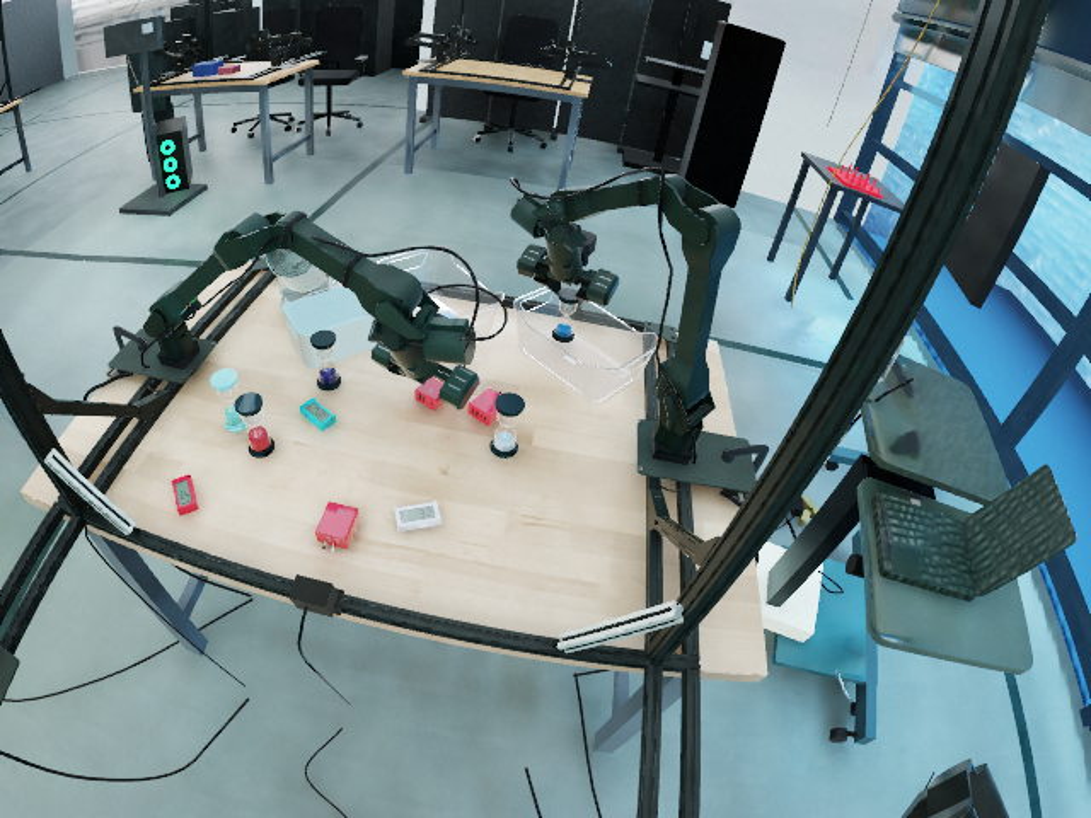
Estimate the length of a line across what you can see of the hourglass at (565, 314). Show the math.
Actual size ≈ 11.1 cm
Edge pixels: (562, 342), (568, 288)
Apparent size = √((568 − 562)² + (342 − 288)²) = 54 px
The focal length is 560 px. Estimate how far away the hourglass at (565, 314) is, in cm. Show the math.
Depth = focal length × actual size / apparent size = 560 × 11.1 / 54 = 115.1 cm
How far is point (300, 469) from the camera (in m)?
0.810
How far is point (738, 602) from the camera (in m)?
0.752
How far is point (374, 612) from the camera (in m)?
0.646
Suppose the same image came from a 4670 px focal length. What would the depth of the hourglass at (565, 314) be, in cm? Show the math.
Depth = focal length × actual size / apparent size = 4670 × 11.1 / 54 = 959.9 cm
